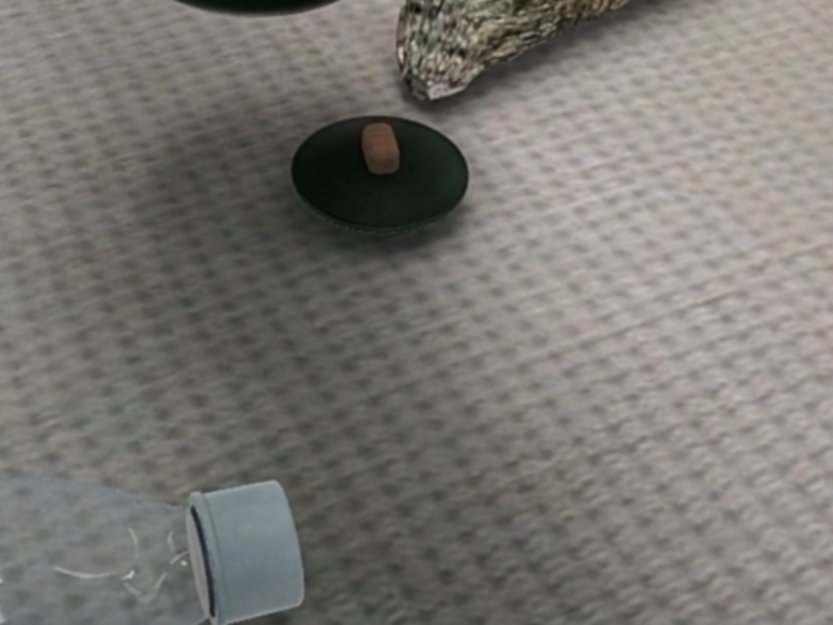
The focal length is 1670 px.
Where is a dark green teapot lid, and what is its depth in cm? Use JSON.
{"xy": [357, 163], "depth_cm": 56.4}
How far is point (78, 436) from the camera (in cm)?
48.9
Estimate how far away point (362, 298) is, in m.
0.539
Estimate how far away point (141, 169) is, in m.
0.590
